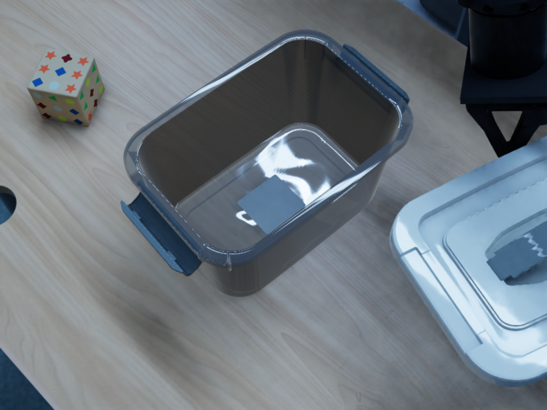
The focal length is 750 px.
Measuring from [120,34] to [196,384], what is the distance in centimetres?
43.7

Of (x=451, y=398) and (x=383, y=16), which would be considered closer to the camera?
(x=451, y=398)

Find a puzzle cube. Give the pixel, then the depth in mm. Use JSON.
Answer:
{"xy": [75, 93], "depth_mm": 782}

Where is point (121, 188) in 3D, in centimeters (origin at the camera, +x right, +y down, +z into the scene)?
(-16.1, -1.7, 79.1)

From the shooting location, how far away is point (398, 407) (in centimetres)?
67.6

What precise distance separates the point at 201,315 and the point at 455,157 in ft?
1.049

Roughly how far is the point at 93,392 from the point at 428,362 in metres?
0.311

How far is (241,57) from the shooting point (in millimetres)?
874

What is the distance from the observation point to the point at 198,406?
679 mm

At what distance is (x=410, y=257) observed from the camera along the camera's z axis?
58.7cm

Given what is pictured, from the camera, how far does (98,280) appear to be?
741 mm

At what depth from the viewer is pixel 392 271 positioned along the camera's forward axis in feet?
2.428

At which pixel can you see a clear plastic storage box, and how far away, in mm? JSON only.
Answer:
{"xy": [254, 145], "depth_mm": 801}

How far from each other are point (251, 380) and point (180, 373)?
0.066 m

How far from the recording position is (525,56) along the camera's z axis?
56.0cm

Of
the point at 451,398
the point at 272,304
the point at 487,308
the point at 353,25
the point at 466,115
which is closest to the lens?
the point at 487,308

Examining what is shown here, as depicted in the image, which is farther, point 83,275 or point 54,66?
point 54,66

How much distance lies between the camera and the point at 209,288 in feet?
2.410

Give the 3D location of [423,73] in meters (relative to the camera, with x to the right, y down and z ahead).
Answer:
(0.172, -0.151, 0.858)
